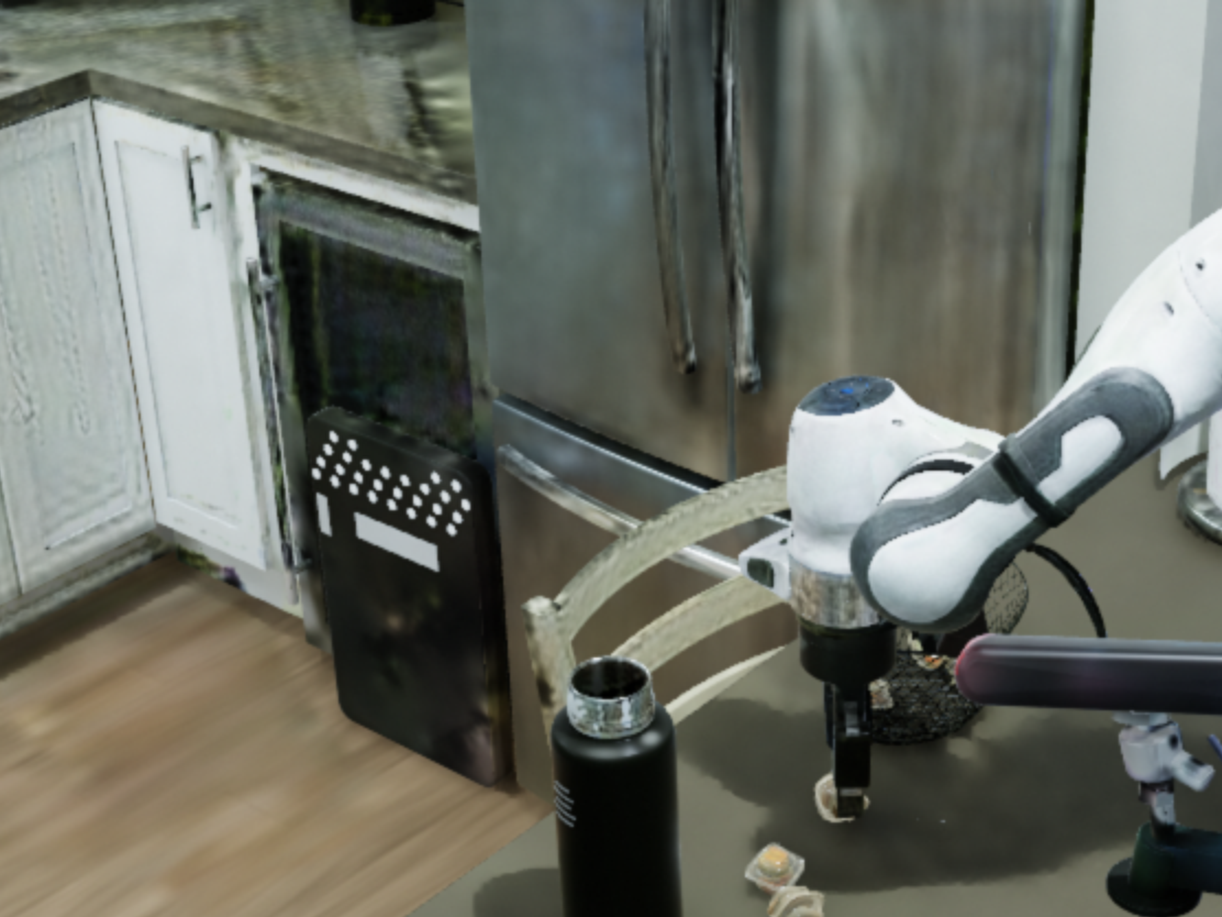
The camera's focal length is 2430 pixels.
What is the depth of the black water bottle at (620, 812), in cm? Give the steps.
True size ≈ 8.8 cm
Edge pixels: (556, 815), (678, 810)
Apparent size = √((678 - 556)² + (815 - 810)²) = 122 px
Distance from the camera = focal length × true size / apparent size = 2430 × 8.8 / 122 = 175.3 cm
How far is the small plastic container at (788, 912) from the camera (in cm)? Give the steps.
True size ≈ 4.1 cm
Edge pixels: (767, 912), (821, 912)
Apparent size = 821 - 767 = 54 px
Distance from the camera = focal length × true size / apparent size = 2430 × 4.1 / 54 = 184.5 cm
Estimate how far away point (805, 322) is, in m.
2.730
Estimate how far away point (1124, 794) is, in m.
1.946
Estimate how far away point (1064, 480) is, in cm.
160.1
